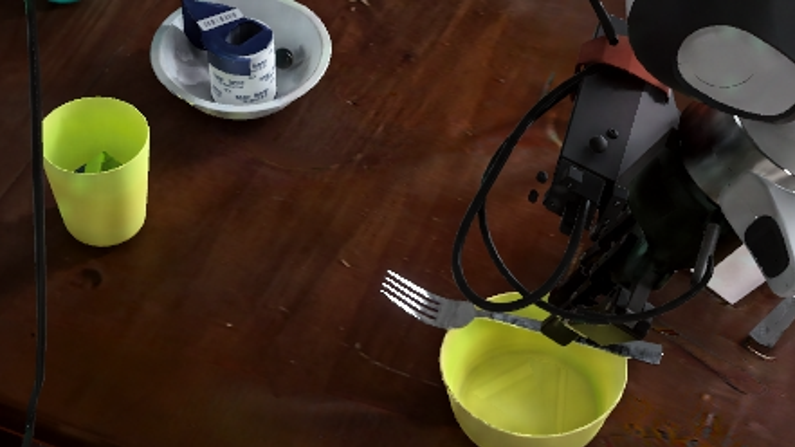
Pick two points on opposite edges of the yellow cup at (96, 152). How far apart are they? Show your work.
Real span ≈ 10.2 cm
Opposite edges: (96, 97), (96, 244)
Span in the image = 244 - 97 = 147 px
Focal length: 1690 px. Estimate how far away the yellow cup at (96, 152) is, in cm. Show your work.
Depth = focal length × real span / span in the image = 1690 × 10.2 / 147 = 117.3 cm
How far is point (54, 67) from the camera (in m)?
1.318
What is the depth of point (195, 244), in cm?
120.1
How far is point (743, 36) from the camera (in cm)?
80.0
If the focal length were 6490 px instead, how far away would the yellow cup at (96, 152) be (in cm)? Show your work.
Depth = focal length × real span / span in the image = 6490 × 10.2 / 147 = 450.3 cm
